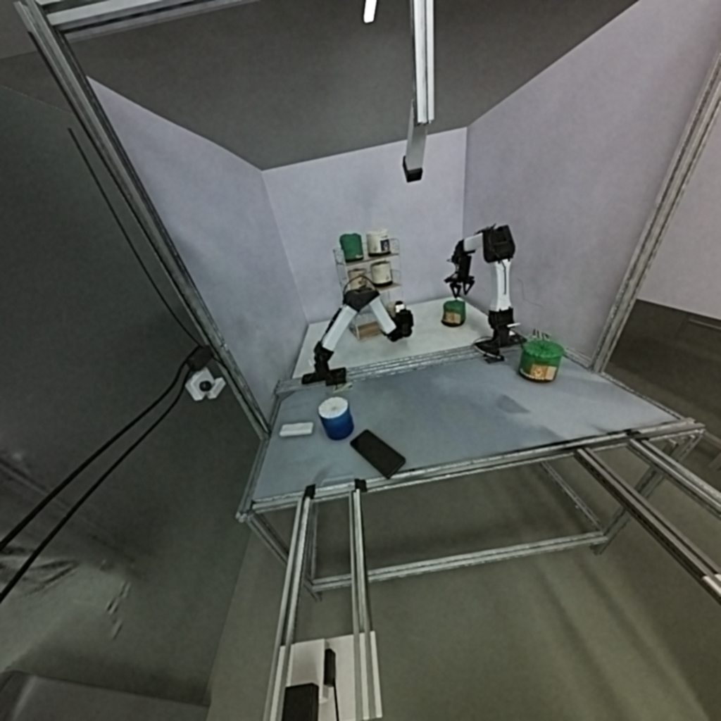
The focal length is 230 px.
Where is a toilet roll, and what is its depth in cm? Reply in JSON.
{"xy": [335, 417], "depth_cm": 70.6}
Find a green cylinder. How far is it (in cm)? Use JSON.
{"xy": [449, 320], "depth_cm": 128.3}
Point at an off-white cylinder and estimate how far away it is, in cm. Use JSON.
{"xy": [380, 248], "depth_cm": 118.9}
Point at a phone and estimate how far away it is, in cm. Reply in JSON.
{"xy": [386, 466], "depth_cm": 64.1}
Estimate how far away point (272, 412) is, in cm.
93.8
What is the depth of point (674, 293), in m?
1.18
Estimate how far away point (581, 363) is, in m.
0.87
